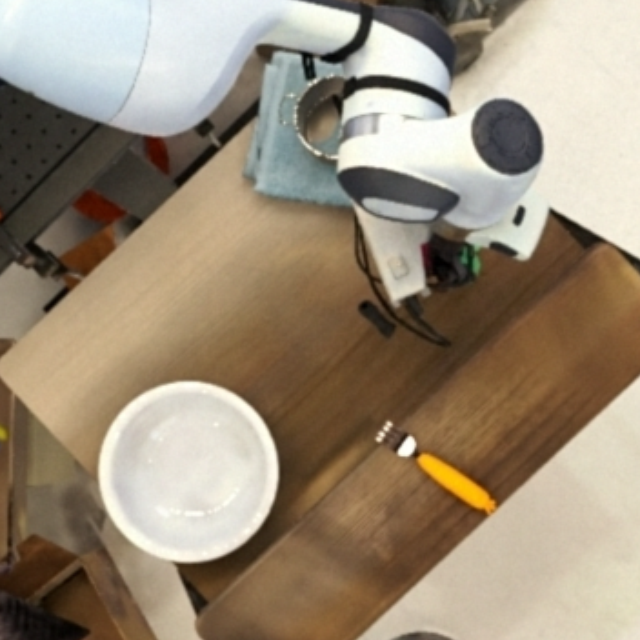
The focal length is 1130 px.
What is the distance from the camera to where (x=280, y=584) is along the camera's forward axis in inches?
49.01

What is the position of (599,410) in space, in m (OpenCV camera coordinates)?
(0.307, 0.099, 1.227)

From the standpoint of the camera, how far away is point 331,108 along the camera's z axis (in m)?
1.382

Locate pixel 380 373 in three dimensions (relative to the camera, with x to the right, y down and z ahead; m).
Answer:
(0.075, 0.066, 1.380)

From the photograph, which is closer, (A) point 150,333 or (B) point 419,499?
(B) point 419,499

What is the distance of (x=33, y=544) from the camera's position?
1.851 meters

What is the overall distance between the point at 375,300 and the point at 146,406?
302 millimetres

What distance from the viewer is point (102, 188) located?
1.693m

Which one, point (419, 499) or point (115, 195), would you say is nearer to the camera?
point (419, 499)

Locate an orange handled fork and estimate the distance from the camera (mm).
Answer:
[451,479], 1218 mm

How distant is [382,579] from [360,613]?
45 mm

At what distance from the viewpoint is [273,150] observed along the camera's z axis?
4.524 feet

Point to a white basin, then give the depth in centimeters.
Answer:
(175, 479), 138.9 centimeters

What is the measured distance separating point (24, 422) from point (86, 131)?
661mm

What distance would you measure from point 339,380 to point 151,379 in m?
0.230

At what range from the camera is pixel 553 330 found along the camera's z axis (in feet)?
4.056

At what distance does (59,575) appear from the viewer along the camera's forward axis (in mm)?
1952

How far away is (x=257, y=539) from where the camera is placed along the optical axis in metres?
1.379

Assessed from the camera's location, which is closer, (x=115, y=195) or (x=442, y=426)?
(x=442, y=426)
